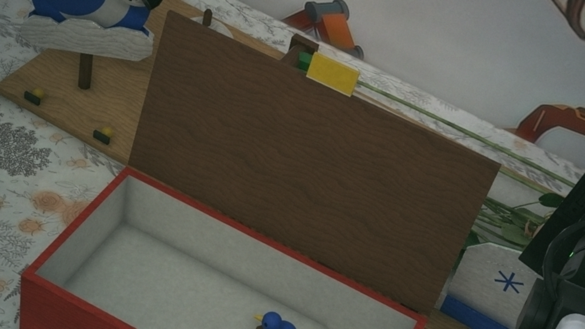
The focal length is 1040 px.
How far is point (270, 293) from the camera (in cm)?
102.8
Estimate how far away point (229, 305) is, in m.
1.017
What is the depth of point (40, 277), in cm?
90.9
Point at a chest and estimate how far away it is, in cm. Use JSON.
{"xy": [354, 189], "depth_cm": 94.1}
